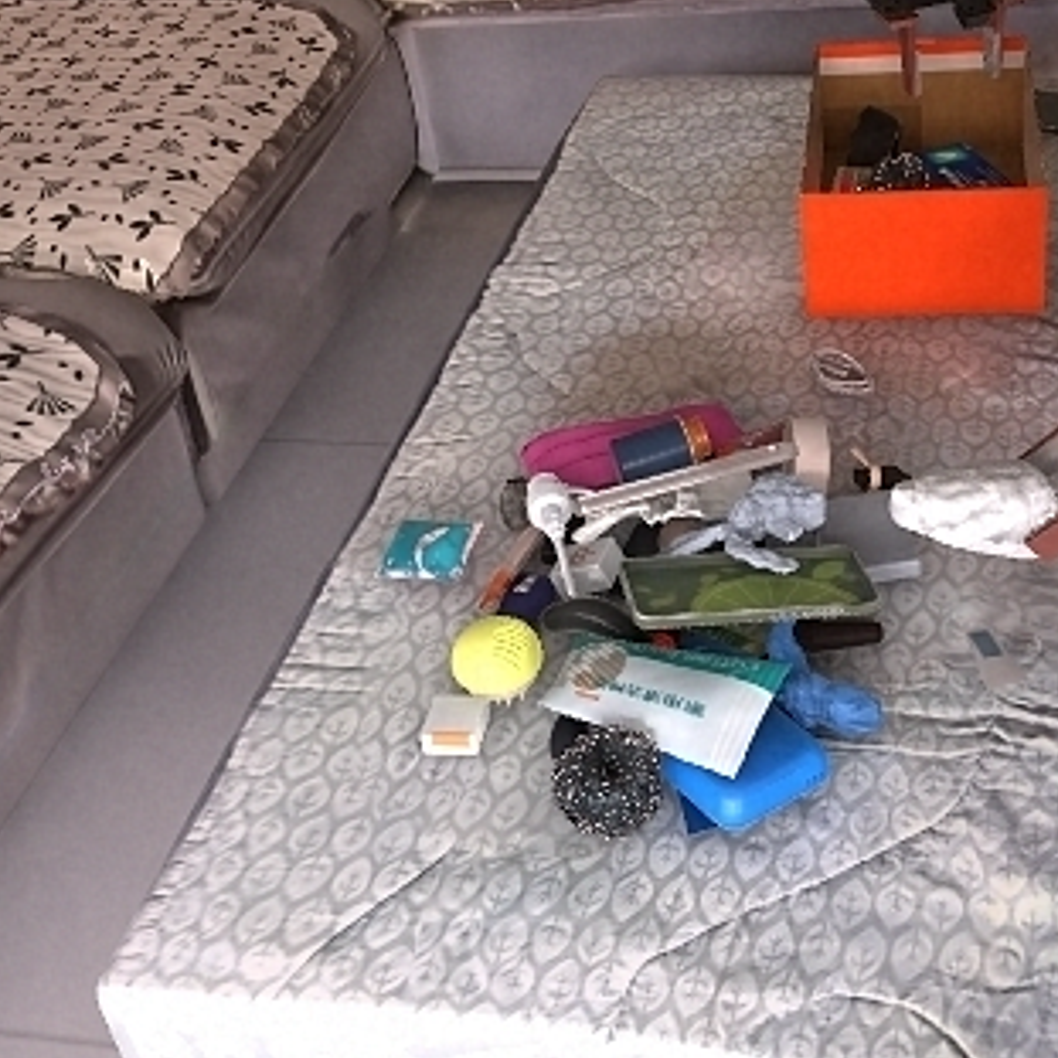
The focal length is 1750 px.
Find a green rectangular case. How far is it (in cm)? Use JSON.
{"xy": [835, 576], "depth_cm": 108.0}
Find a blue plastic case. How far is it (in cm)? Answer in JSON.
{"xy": [780, 760], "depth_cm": 94.6}
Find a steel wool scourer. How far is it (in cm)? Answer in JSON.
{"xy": [620, 767], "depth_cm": 94.6}
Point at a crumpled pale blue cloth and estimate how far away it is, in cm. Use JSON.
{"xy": [784, 511], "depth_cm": 109.8}
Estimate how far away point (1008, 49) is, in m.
1.538
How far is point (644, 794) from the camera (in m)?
0.933
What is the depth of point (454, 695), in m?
1.030
